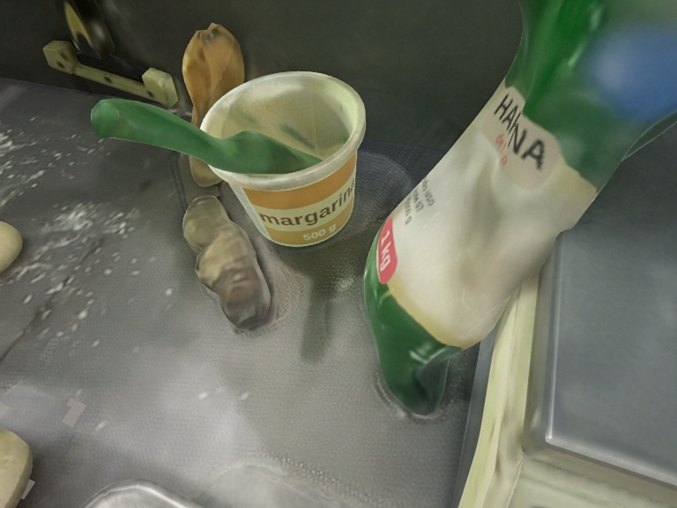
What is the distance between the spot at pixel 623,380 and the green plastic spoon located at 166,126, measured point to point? 19.3 cm.
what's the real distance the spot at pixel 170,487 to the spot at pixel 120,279 16.8 cm.
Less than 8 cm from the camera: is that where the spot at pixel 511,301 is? No.
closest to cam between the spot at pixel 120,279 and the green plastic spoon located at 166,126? The green plastic spoon located at 166,126.
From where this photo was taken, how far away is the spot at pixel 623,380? 12.5 cm.
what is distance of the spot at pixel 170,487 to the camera 23.3 cm.
